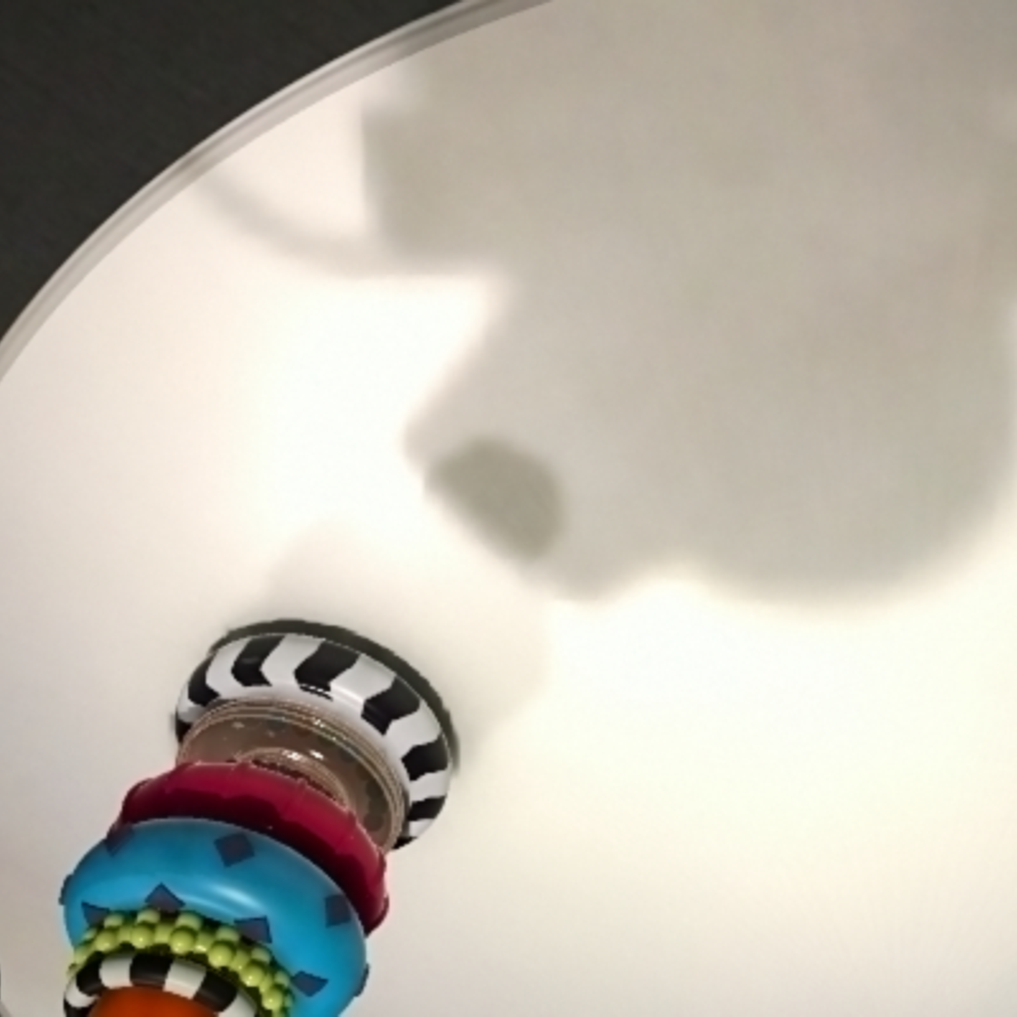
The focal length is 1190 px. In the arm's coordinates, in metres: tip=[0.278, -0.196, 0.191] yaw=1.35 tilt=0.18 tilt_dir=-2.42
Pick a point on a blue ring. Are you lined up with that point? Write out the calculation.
Blue ring: at (225, 873)
Where the gripper would land: (767, 58)
Offset right in the picture ≈ -0.141 m
Offset up in the picture ≈ -0.210 m
Picture right, in the arm's axes = (cos(yaw), sin(yaw)) = (cos(1.35), sin(1.35)) = (0.219, 0.976)
Picture up, in the arm's axes = (-sin(yaw), cos(yaw)) = (-0.976, 0.219)
Move = offset right * picture right + offset up * picture up = -0.141 * (0.219, 0.976) + (-0.210) * (-0.976, 0.219) = (0.174, -0.184) m
Goal = tip + move = (0.278, -0.196) + (0.174, -0.184) = (0.452, -0.380) m
Length of the move = sqrt(0.174^2 + (-0.184)^2) = 0.253 m
Lined up (within 0.02 m)? 0.253 >= 0.02, so no
